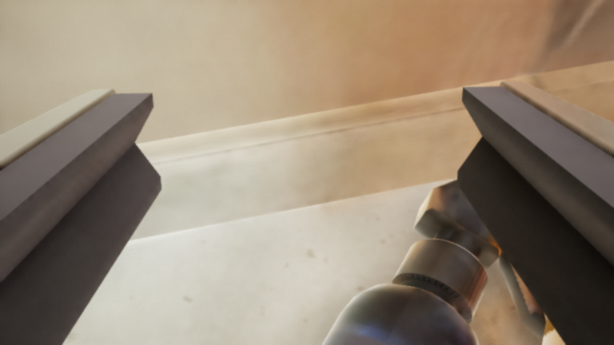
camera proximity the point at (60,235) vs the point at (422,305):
the point at (60,235)
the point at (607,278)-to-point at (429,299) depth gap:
123 millimeters
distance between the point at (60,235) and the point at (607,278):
69 millimeters
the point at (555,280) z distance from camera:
80 millimeters
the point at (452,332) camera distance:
188 millimeters
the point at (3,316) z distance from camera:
68 millimeters
